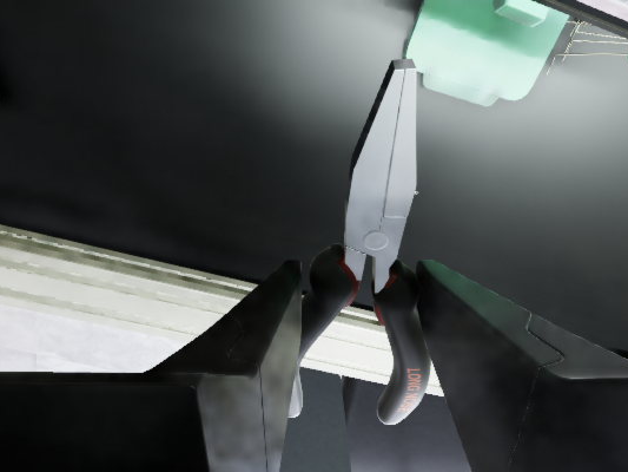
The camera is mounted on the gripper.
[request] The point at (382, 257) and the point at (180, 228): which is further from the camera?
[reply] The point at (180, 228).
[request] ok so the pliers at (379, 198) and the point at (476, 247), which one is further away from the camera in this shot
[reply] The point at (476, 247).
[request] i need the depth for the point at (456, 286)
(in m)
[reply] 0.090 m.
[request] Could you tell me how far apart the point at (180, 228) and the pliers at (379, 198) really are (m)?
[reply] 0.176 m.
